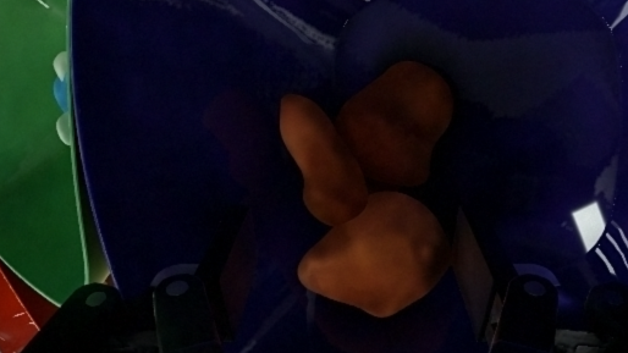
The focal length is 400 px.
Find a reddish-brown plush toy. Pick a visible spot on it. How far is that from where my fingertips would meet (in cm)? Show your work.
Where the fingertips would meet: at (354, 224), depth ≈ 13.0 cm
Reddish-brown plush toy: at (389, 236), depth ≈ 11.4 cm
Ahead = object depth - fingertip depth = 11.4 - 13.0 = -1.6 cm
Right of the fingertips ≈ 1.0 cm
Down from the fingertips ≈ 0.2 cm
Distance = √(ahead² + right² + down²) = √((-1.6)² + 1.0² + 0.2²) = 1.9 cm
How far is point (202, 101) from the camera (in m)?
0.127
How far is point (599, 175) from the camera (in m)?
0.122
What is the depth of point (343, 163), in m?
0.114
